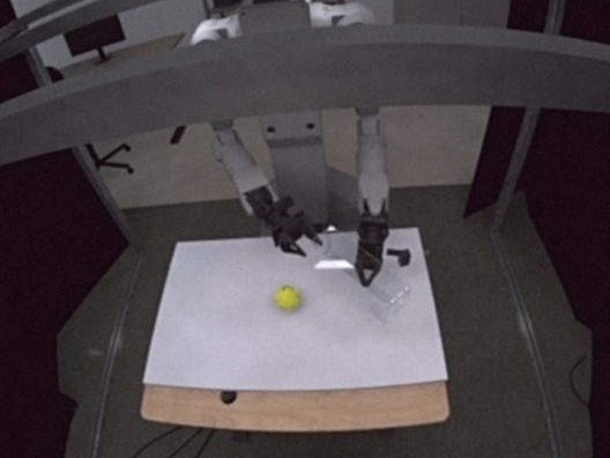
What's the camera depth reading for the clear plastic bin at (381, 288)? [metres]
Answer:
0.743
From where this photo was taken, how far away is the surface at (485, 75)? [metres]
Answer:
0.254
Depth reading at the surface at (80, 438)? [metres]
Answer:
1.346
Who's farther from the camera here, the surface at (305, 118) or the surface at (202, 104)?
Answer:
surface at (305, 118)
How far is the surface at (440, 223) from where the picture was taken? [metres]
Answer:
1.992
